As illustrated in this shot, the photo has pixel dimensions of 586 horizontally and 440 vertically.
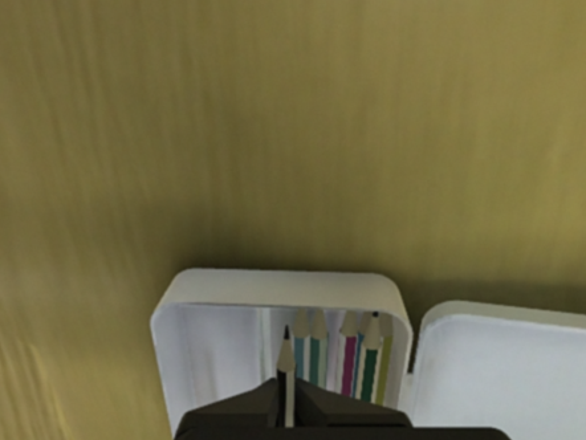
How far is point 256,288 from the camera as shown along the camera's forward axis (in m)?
0.15

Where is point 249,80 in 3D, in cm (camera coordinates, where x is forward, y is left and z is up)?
(14.1, 1.3, 4.2)

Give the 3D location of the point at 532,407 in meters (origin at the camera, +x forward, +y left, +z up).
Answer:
(0.162, -0.085, -0.067)

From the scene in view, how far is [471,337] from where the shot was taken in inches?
6.10

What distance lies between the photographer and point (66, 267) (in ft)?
0.57

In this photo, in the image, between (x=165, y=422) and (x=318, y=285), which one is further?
(x=165, y=422)

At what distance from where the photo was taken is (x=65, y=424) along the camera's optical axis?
21.5 cm

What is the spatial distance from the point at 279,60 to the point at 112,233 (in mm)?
86

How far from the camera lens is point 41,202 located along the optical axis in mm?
163

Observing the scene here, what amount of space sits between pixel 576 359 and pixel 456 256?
0.162 ft

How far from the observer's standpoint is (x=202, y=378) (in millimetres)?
192

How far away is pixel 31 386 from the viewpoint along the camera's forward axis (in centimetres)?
20.5

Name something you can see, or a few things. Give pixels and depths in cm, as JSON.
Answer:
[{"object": "dark green pencil", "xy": [369, 358], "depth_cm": 16.3}, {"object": "medium green pencil", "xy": [320, 337], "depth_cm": 17.0}]

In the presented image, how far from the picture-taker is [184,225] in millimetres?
164

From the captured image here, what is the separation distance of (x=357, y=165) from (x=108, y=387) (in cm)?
15.1

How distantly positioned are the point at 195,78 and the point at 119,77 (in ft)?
0.08

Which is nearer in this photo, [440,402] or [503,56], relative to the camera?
[503,56]

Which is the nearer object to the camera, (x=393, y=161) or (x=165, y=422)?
(x=393, y=161)
